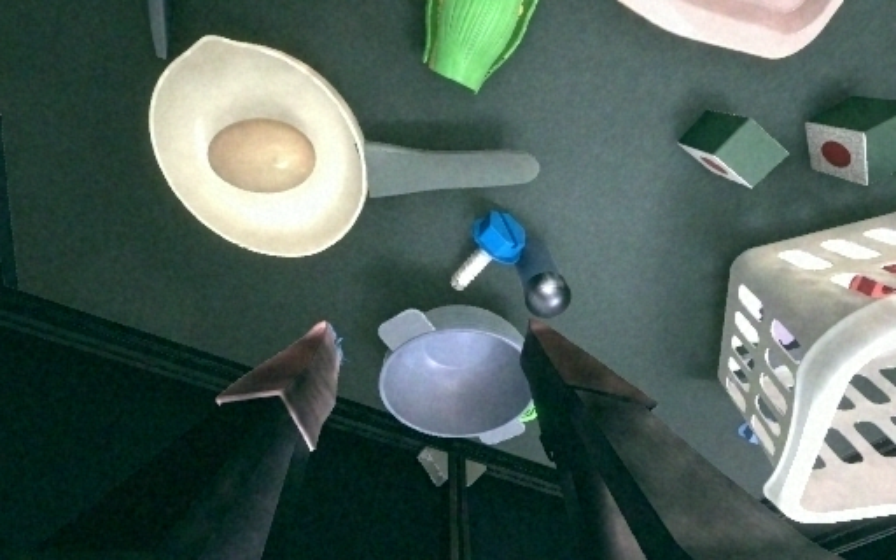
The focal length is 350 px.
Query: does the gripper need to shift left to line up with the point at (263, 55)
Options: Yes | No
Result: Yes
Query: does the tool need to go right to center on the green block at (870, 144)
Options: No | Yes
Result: Yes
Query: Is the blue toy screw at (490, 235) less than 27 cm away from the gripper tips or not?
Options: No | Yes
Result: Yes
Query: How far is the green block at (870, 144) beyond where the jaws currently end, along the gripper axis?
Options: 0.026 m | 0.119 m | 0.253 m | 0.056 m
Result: 0.119 m
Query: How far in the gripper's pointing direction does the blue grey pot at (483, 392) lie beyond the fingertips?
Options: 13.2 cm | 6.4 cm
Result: 13.2 cm
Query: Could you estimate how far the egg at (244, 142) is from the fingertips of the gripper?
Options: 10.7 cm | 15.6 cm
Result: 15.6 cm
